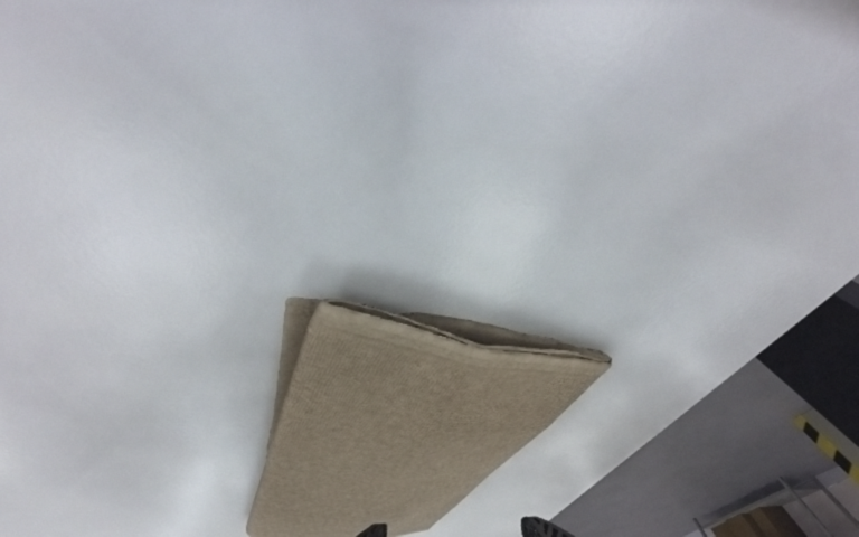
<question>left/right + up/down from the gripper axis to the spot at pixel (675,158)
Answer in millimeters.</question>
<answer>Right 98 mm, up 118 mm.</answer>
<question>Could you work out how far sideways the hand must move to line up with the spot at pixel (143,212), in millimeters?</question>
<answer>Left 122 mm.</answer>
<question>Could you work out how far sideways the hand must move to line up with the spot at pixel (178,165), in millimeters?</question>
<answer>Left 101 mm.</answer>
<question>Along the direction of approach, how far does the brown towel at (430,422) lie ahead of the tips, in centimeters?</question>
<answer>About 7.9 cm.</answer>
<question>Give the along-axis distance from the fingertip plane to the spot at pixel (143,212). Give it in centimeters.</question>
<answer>About 4.1 cm.</answer>
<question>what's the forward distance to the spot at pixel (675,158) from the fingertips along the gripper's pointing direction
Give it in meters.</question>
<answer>About 0.057 m.</answer>
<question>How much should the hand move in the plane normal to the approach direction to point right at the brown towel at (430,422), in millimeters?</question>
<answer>Left 8 mm, down 34 mm.</answer>
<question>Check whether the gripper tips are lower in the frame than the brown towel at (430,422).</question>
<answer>Yes.</answer>
